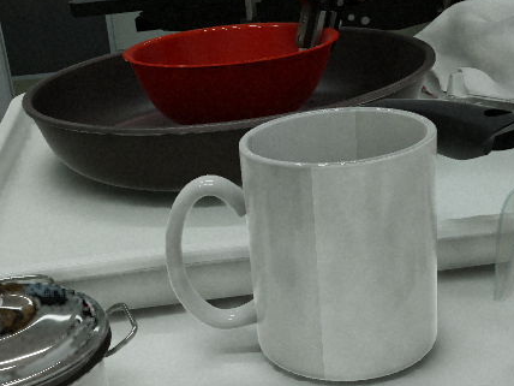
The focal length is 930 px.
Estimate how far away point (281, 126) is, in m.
0.423
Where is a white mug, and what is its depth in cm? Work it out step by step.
Position in the image: (352, 205)
Opposite edges: (164, 244), (436, 244)
Size in the image = 436 - 164 = 272 px
Physical size: about 11.6 cm
Depth = focal length * physical size / size in the image = 930 * 11.6 / 272 = 39.7 cm
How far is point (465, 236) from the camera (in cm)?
47.3
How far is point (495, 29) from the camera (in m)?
0.765
